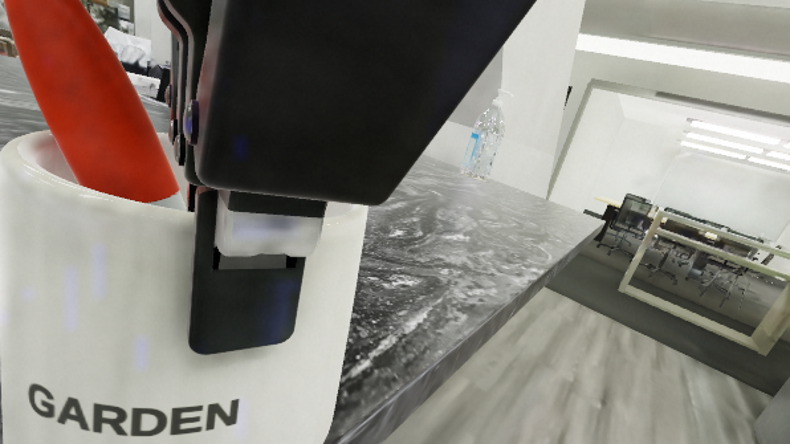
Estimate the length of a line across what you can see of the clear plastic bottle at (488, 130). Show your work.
True size ≈ 30.3 cm
Endpoints: (472, 177), (503, 90)
Size in the image = √((503 − 472)² + (177 − 90)²) = 92 px
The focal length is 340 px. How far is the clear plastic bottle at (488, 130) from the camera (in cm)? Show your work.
Depth = focal length × true size ÷ size in the image = 340 × 30.3 ÷ 92 = 112.0 cm
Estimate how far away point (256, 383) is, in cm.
9.2
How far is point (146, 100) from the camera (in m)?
0.79
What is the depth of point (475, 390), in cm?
164.8
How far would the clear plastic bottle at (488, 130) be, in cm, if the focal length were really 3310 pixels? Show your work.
Depth = focal length × true size ÷ size in the image = 3310 × 30.3 ÷ 92 = 1090.1 cm
